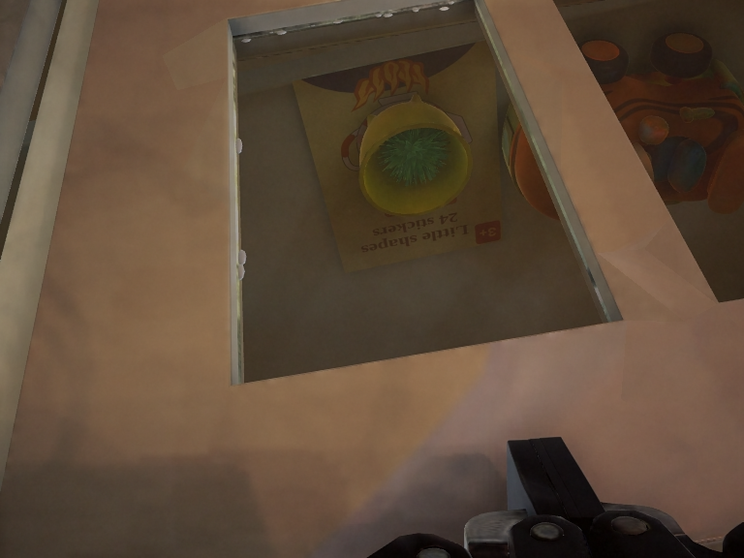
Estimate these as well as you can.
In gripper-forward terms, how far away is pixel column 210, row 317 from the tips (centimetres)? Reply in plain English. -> 6.2 centimetres forward.
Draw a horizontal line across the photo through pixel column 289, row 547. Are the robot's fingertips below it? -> No.
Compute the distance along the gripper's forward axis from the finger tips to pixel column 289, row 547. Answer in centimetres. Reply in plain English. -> I'd say 0.7 centimetres.
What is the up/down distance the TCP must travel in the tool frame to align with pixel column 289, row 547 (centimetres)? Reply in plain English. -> Estimate: 1.9 centimetres down.
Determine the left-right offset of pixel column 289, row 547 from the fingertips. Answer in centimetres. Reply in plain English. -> My estimate is 5.3 centimetres left.
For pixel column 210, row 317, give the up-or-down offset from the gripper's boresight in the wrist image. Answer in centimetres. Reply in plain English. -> Should be 2.2 centimetres up.
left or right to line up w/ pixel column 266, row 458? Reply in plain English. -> Going by the photo, left.
